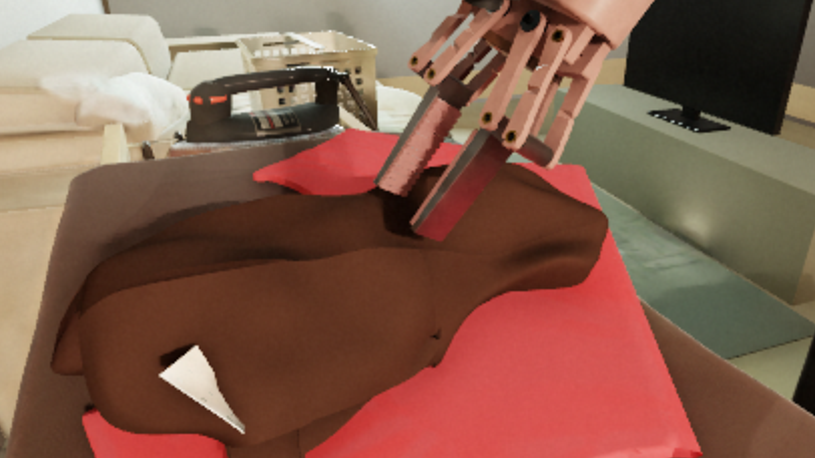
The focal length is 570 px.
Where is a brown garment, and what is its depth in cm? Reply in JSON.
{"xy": [205, 312], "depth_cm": 22.8}
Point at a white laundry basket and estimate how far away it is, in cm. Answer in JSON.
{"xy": [251, 47], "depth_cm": 162.7}
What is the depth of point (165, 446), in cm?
25.7
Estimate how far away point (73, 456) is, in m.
0.260
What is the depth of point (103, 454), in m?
0.252
